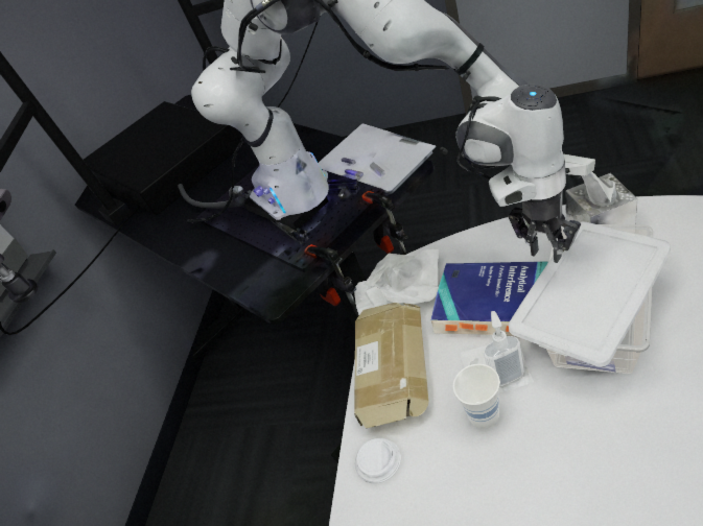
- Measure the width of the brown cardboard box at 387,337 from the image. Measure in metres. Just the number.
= 0.15
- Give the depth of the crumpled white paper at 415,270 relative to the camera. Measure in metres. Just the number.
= 1.47
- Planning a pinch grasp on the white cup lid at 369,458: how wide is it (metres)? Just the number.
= 0.09
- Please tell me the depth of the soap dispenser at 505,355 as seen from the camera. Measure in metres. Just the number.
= 1.13
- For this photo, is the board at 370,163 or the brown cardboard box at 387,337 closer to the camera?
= brown cardboard box
